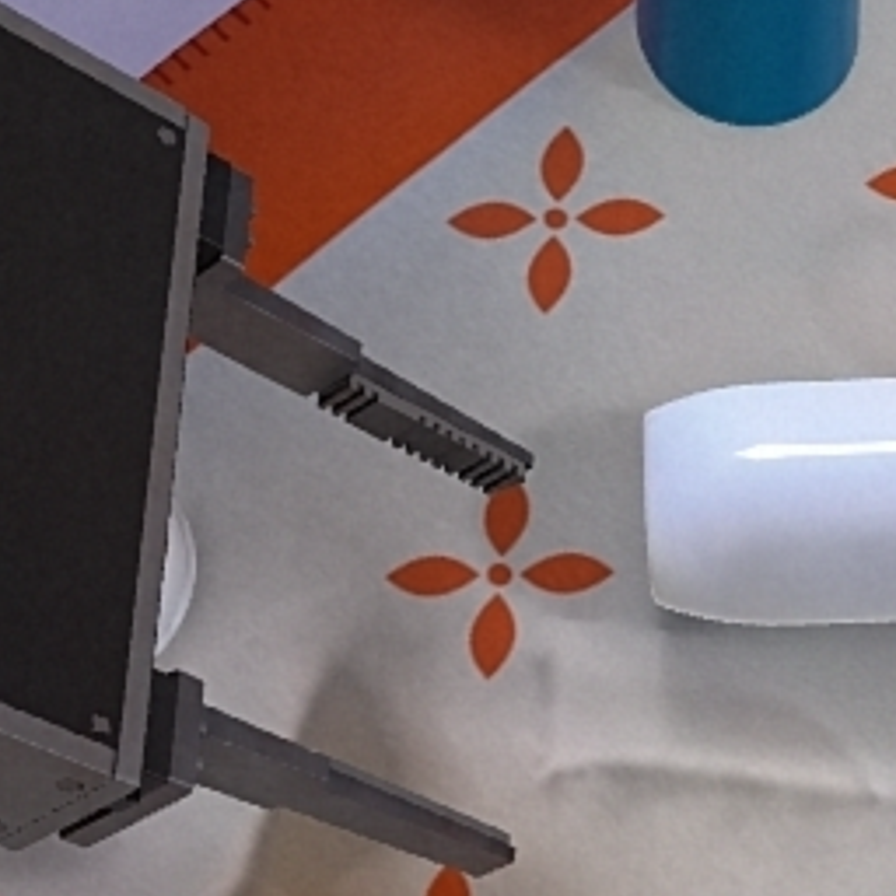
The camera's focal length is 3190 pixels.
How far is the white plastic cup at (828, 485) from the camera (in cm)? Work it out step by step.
Actual span ≈ 6.1 cm
Opposite edges: (823, 381), (835, 622)
Apparent span = √((835 − 823)² + (622 − 381)²) = 241 px
Depth = focal length × actual span / apparent span = 3190 × 6.1 / 241 = 80.7 cm
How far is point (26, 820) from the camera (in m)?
0.622
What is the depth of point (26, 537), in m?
0.609
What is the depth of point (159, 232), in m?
0.661
